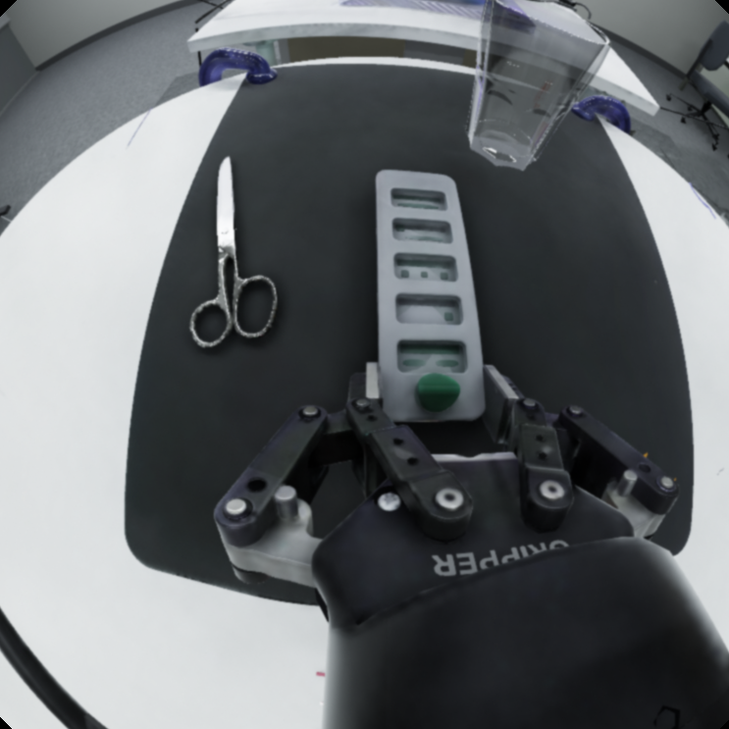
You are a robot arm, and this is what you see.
Would the scissors seen at (226, 180) be more than 140 mm from the camera in this shot?
Answer: yes
Would the spot at pixel (327, 26) be more than 600 mm from the camera in this shot?
Answer: no
Would the blue clamp seen at (256, 75) be more than 100 mm from the camera in this shot?
Answer: yes
Would the clear cup seen at (509, 113) be more than 80 mm from the camera in this shot?
Answer: yes
Would the spot at pixel (565, 333) be more than 90 mm from the camera in this shot?
Answer: yes
